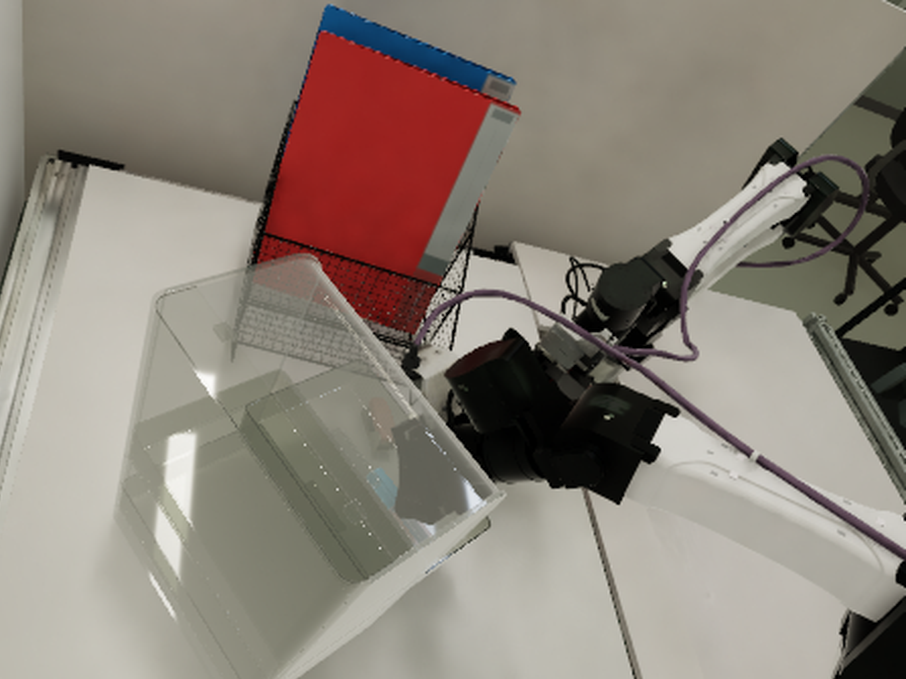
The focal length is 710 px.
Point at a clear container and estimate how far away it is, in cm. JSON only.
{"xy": [325, 487], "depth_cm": 45.8}
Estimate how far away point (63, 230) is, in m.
0.95
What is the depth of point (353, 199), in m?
0.86
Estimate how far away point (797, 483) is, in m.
0.50
